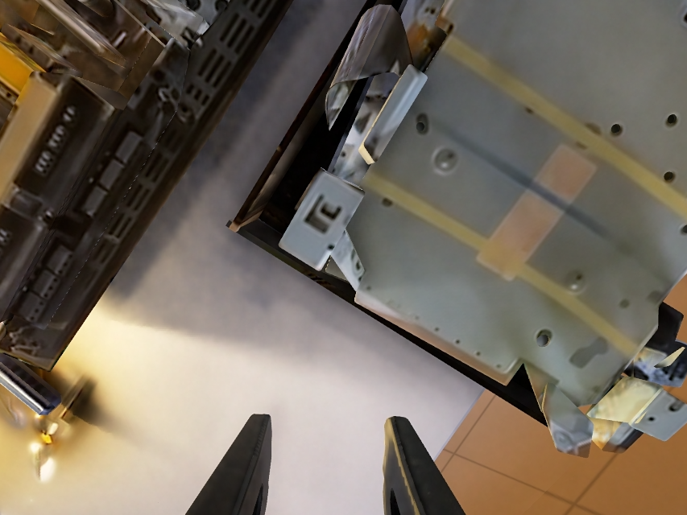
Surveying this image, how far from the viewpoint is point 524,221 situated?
14.2cm

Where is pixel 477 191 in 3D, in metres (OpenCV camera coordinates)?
(0.049, -0.025, 0.139)

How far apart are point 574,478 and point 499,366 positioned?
48.52 inches

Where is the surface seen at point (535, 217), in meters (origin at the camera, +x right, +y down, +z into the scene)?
(0.072, -0.015, 0.142)

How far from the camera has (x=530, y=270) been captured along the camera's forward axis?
14.6 cm

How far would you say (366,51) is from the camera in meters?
0.107

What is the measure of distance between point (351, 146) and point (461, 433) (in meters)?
1.055

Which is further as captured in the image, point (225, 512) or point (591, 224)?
point (591, 224)

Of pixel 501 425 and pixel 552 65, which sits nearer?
pixel 552 65

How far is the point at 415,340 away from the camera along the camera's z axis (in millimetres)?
161

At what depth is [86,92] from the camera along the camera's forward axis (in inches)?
4.67

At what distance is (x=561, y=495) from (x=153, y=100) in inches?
54.81

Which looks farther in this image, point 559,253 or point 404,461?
point 559,253

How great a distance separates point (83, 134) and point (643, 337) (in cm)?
22.5

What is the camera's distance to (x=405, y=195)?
13.8 centimetres

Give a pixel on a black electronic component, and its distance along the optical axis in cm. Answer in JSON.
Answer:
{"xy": [62, 188], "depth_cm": 12.6}

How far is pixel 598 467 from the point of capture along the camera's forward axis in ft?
3.494

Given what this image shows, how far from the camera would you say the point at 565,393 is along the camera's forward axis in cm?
15.7
